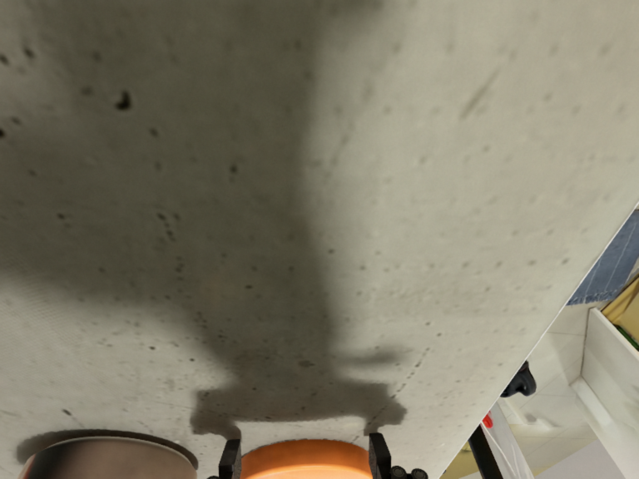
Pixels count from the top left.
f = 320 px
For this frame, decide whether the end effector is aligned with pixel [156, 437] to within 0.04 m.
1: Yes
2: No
2
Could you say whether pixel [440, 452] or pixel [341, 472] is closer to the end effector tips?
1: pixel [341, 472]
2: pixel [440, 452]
1
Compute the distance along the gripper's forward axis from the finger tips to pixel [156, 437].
0.006 m
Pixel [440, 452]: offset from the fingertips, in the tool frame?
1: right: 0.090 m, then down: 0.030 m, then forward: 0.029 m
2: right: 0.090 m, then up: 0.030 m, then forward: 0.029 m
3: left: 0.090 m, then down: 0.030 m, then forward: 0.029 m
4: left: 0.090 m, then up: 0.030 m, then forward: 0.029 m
1
